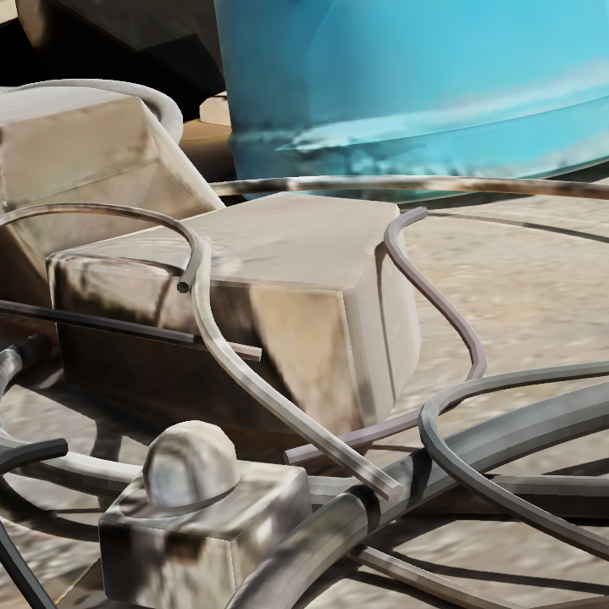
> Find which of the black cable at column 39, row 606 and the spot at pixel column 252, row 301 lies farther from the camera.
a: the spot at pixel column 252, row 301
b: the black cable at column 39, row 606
a
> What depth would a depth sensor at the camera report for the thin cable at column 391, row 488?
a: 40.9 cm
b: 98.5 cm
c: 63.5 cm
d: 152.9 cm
c
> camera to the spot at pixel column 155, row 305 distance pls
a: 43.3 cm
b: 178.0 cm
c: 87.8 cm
c
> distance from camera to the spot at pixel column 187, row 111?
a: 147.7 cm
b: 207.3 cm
b
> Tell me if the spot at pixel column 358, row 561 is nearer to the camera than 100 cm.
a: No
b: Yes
b
